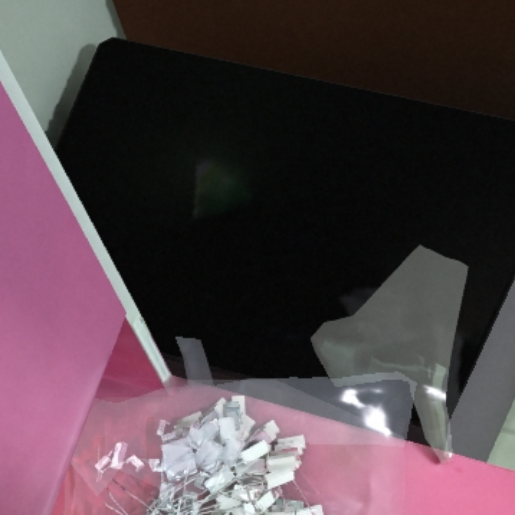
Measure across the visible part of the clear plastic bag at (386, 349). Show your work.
Actual size ≈ 10.5 cm
Edge pixels: (312, 344), (449, 355)
Size in the image = √((449 − 312)² + (355 − 344)²) = 137 px
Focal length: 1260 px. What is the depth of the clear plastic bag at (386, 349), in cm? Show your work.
Distance from the camera = focal length × actual size ÷ size in the image = 1260 × 10.5 ÷ 137 = 96.6 cm
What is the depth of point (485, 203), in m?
1.03
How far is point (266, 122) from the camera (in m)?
1.09
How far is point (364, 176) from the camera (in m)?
1.06
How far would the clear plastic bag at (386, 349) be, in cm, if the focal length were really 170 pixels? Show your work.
Distance from the camera = focal length × actual size ÷ size in the image = 170 × 10.5 ÷ 137 = 13.0 cm
